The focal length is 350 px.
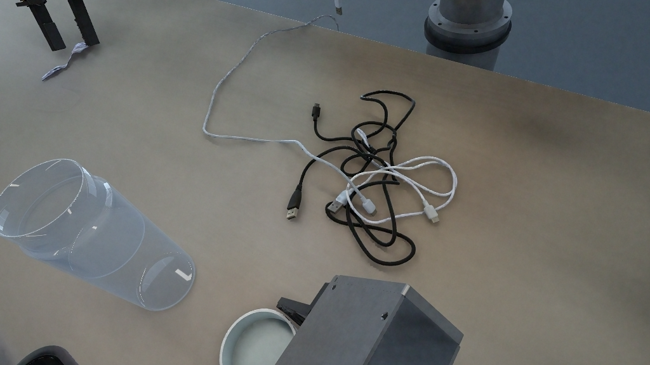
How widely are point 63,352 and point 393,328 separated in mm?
359

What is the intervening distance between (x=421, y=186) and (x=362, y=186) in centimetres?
6.8

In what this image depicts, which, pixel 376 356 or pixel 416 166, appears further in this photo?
pixel 416 166

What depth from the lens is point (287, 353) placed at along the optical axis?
0.703ft

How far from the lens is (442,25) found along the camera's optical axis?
58.7 cm

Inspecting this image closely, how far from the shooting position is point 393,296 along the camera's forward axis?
0.563 feet

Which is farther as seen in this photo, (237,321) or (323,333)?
(237,321)

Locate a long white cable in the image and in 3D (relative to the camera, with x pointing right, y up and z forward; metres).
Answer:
[366, 203], at (0.045, -0.022, 0.374)

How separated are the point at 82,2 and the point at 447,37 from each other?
655 millimetres

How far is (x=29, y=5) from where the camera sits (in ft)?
2.03

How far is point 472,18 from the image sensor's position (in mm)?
559

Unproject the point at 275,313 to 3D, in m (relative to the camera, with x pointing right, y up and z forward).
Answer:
(-0.044, -0.117, 0.311)

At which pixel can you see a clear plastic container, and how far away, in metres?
(81,237), 0.242 metres

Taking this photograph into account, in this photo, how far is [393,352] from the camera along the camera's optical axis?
0.16 metres

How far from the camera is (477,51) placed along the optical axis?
0.58 meters

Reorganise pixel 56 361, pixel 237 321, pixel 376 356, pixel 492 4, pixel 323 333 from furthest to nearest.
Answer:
pixel 492 4, pixel 56 361, pixel 237 321, pixel 323 333, pixel 376 356

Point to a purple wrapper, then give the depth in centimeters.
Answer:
[79, 47], 66.8 centimeters

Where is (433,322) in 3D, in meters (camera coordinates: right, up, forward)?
(0.054, -0.069, 0.172)

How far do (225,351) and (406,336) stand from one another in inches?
7.99

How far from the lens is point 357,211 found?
37.3cm
